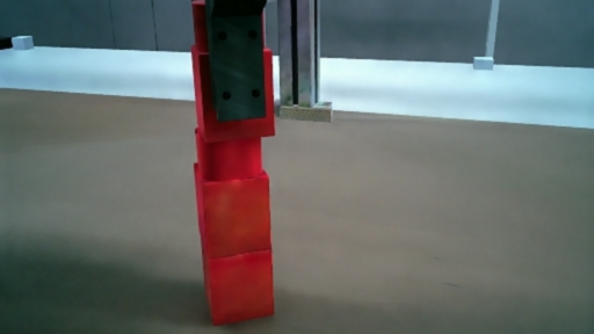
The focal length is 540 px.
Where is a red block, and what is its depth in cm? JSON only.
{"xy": [224, 219], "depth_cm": 25.6}
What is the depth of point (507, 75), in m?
1.162
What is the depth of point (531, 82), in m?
1.093
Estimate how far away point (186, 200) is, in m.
0.423
